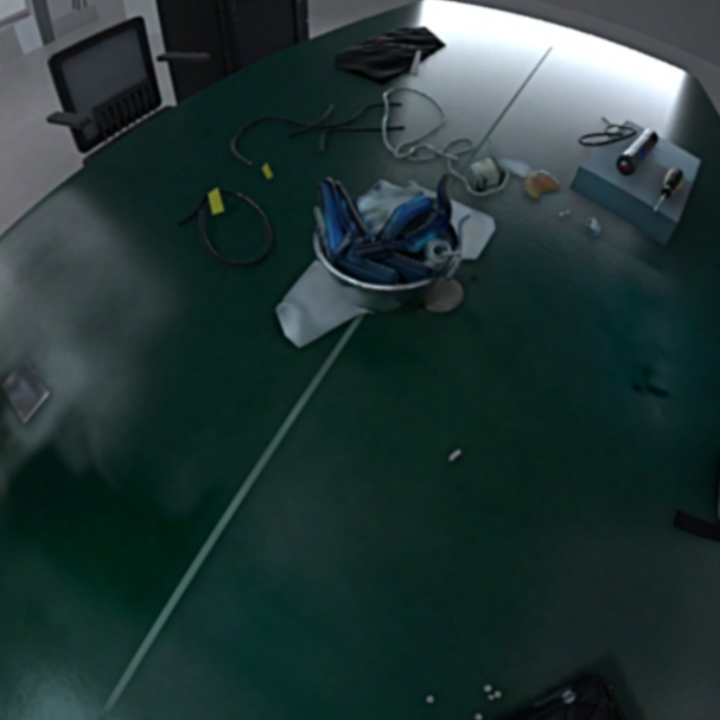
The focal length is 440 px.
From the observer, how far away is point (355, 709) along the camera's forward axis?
240mm

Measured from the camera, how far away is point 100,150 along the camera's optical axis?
1231mm

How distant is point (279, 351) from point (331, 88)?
64.6cm

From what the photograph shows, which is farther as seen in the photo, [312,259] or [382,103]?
[382,103]

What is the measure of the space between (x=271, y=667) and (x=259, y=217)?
0.48 metres

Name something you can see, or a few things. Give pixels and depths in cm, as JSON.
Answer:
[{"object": "black cloth", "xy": [355, 62], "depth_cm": 84.8}, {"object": "blue handles", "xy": [381, 247], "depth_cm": 40.5}, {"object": "chair", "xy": [110, 94], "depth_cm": 118.7}, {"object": "pale grey sheet", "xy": [380, 198], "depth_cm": 43.2}, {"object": "small flat plate", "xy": [17, 386], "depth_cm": 38.4}]

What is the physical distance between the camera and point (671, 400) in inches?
14.34

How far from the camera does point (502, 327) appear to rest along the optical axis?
0.42m

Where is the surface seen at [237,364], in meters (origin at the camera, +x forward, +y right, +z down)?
(0.401, -0.115, 0.005)

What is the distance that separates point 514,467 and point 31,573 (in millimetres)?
436

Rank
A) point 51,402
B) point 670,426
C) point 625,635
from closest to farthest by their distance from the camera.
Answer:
point 625,635 < point 670,426 < point 51,402

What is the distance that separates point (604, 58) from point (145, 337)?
1547 millimetres

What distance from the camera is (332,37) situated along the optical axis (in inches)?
39.78

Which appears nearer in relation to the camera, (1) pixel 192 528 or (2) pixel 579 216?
(1) pixel 192 528

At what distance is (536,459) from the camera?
0.34 meters

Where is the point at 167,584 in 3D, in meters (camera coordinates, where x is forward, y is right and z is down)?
(0.290, -0.151, 0.175)

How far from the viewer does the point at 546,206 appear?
1.752 feet

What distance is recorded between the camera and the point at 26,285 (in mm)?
474
